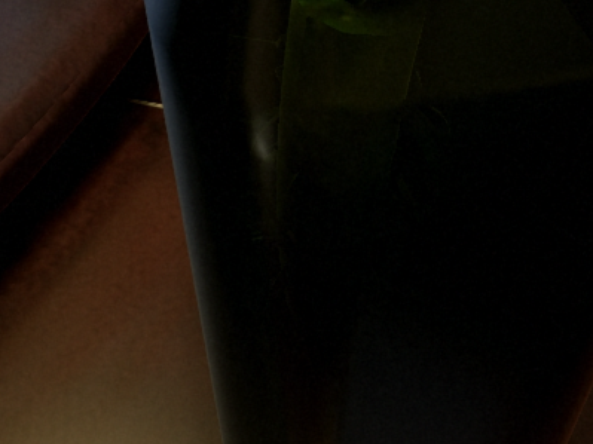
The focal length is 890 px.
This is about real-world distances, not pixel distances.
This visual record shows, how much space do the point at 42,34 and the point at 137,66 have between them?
0.066 meters

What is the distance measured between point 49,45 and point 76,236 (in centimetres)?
6.1

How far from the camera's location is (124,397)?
244 mm

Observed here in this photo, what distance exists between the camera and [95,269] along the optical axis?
0.274m

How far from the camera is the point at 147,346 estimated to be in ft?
0.836

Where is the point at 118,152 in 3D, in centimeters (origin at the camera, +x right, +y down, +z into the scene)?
(-6.2, -2.4, 30.7)

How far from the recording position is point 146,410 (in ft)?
0.793

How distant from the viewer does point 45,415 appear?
241 millimetres

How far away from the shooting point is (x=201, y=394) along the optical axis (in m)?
0.245

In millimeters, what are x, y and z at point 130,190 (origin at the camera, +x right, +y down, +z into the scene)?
(-56, -10, 295)

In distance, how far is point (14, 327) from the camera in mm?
260

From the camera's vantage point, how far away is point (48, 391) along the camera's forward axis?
0.246 metres

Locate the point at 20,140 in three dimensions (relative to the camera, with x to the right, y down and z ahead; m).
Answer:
(-0.080, -0.024, 0.252)

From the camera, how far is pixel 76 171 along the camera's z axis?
0.990ft

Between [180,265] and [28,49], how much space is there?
8.2 cm
